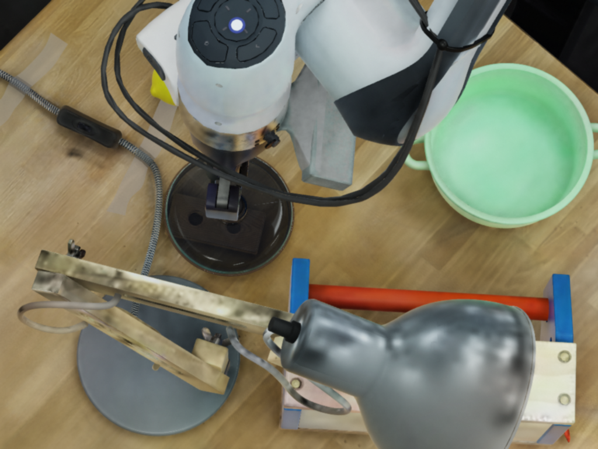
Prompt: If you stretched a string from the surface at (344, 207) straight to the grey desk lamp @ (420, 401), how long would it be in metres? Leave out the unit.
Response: 0.47

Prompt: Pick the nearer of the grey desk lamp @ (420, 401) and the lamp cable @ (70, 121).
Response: grey desk lamp

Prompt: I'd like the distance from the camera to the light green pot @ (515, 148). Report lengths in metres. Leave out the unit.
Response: 1.81

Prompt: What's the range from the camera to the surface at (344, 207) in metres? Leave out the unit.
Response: 1.80

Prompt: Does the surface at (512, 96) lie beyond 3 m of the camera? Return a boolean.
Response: false

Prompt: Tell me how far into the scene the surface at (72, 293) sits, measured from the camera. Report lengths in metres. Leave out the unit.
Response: 1.51

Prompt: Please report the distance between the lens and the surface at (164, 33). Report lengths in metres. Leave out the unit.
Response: 1.50

